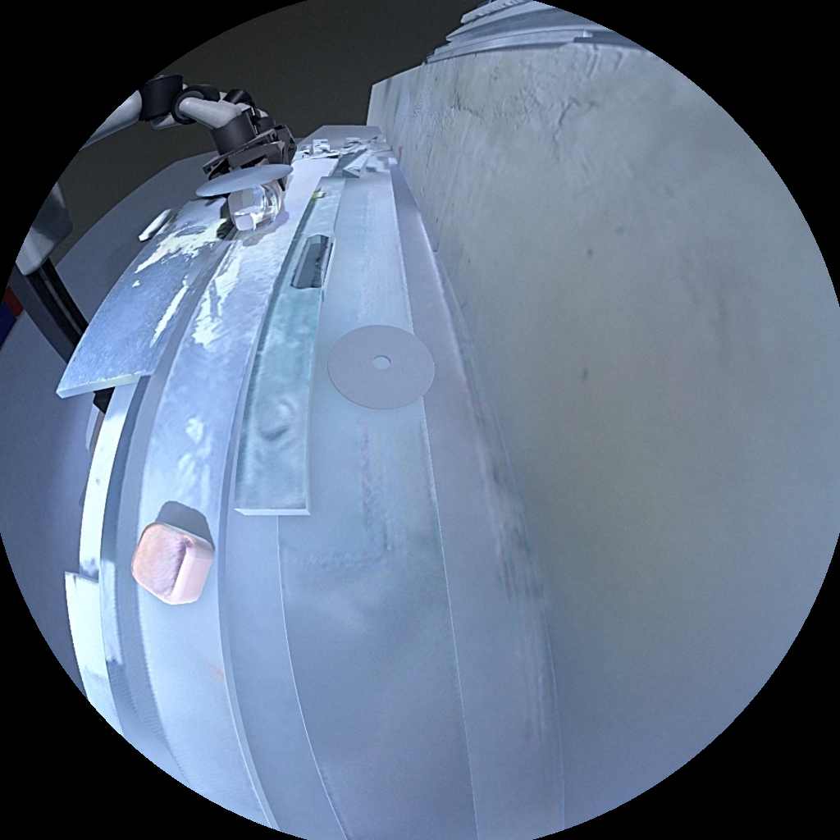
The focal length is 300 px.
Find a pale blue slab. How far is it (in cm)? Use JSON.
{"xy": [171, 257], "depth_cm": 29.3}
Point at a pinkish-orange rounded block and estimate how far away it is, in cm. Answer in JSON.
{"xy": [181, 571], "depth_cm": 12.3}
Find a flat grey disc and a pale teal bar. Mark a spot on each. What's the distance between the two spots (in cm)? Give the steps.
Flat grey disc: pixel (358, 362), depth ≈ 25.5 cm
Pale teal bar: pixel (280, 414), depth ≈ 19.9 cm
Difference in the image plane ≈ 6.5 cm
Depth difference = 25.5 − 19.9 = 5.6 cm
Total distance = √(difference in the image plane² + depth difference²) = √(6.5² + 5.6²) = 8.6 cm
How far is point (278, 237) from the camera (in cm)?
34.0
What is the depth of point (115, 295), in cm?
24.4
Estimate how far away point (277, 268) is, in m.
0.305
